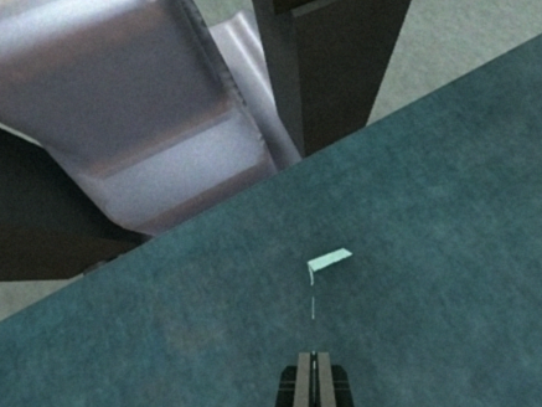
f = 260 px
Relative to the camera, the spot at (83, 142) sits at a depth of 33.7 cm.
Relative to the camera, the spot at (220, 73) sits at a depth of 36.1 cm.
Relative to the camera, the spot at (114, 250) sits at a depth of 54.1 cm.
Relative to the camera, the spot at (15, 21) sits at a depth of 22.4 cm.
